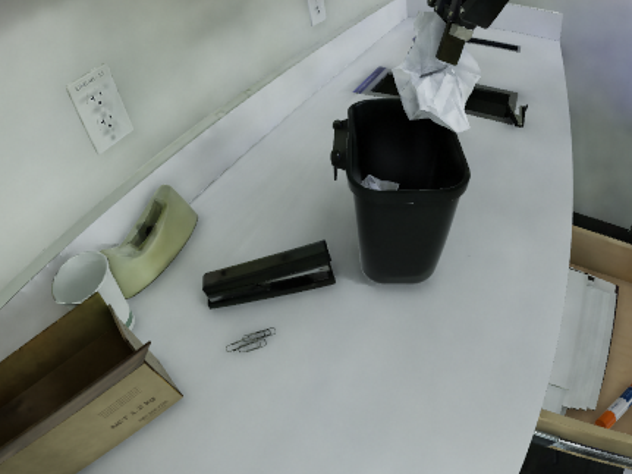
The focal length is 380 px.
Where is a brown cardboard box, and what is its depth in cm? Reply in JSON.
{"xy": [49, 442], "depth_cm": 26.3}
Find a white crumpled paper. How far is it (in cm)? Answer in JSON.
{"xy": [418, 72], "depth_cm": 33.8}
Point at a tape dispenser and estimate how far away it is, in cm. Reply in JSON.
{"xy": [164, 223], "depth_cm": 53.3}
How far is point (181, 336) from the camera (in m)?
0.443
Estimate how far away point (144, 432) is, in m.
0.347
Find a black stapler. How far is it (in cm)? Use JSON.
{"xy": [260, 278], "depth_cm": 44.8}
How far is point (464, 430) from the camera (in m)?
0.291
